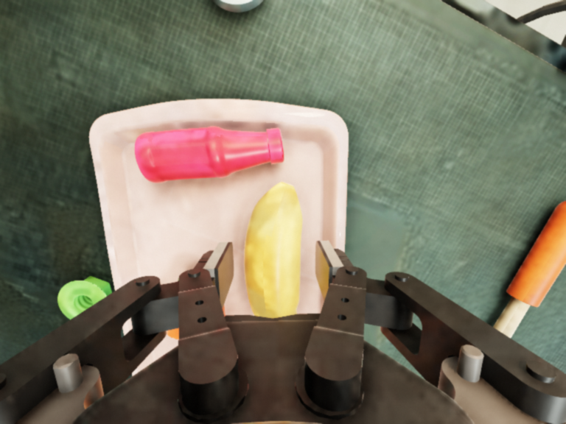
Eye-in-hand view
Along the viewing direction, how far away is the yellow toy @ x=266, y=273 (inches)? 6.0 inches
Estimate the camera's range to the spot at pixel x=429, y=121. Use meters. 0.173 meters
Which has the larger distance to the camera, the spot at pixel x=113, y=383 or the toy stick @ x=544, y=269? the toy stick @ x=544, y=269
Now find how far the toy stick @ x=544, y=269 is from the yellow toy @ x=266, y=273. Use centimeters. 18.6 centimeters
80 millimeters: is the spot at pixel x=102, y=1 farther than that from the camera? yep
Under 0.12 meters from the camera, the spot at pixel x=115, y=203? nope
